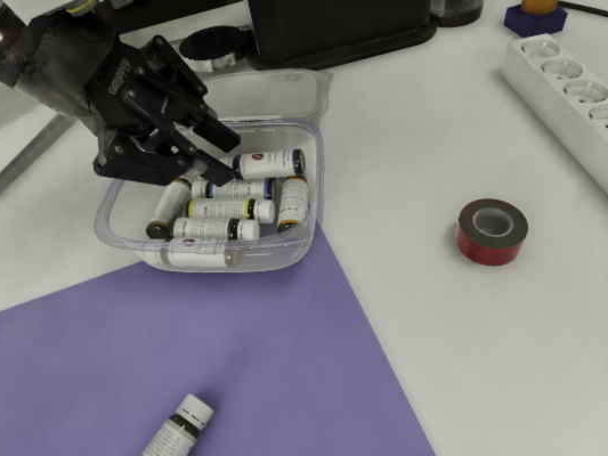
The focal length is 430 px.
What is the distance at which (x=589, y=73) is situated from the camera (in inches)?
16.48

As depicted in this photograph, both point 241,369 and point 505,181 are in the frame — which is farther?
point 505,181

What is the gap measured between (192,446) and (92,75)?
249mm

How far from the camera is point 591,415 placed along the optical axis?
0.874 ft

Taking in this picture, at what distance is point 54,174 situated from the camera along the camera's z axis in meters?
0.494

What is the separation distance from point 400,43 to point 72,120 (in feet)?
1.412

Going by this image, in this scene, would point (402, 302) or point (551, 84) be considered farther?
point (551, 84)

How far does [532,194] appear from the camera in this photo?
0.384 m

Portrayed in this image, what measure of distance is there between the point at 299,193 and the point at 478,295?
172 millimetres

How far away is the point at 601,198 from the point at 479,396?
0.713ft

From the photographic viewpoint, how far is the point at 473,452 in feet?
0.864

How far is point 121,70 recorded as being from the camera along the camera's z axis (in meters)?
0.320

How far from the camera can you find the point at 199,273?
377 millimetres

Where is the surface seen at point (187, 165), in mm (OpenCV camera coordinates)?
(-91, -49, 340)

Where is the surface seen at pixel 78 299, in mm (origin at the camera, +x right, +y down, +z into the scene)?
(-194, 61, 377)

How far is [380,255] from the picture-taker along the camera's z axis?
364mm

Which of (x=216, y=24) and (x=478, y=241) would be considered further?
(x=216, y=24)

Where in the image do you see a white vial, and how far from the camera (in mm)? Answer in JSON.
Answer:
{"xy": [262, 167], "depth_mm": 389}
